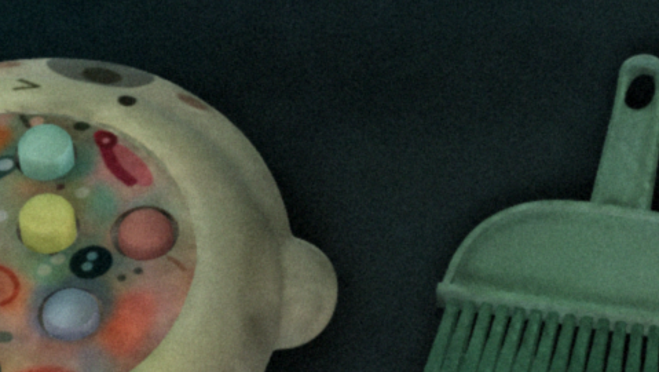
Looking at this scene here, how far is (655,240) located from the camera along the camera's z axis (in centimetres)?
139.3

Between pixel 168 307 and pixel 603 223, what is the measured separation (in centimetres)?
18.3

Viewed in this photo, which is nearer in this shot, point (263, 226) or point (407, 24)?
point (263, 226)

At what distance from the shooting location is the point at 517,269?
138.7 cm

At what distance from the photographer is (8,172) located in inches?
53.94

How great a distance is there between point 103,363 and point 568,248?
7.74 inches

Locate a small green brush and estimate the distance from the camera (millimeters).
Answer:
[551, 273], 1385 millimeters

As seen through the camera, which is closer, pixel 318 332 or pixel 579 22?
pixel 318 332

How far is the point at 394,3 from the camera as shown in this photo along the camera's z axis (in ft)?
4.873

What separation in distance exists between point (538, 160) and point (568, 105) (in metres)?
0.031

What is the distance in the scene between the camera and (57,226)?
134.1 centimetres

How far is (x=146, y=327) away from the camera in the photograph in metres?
1.323

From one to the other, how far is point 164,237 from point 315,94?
13.6 centimetres

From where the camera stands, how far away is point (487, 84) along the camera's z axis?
4.779 feet

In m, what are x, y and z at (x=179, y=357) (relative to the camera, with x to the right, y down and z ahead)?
(-0.055, 0.063, 1.317)

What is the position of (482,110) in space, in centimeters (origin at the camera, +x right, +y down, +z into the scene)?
(6.2, -3.0, 144.8)

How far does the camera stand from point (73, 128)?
54.45 inches
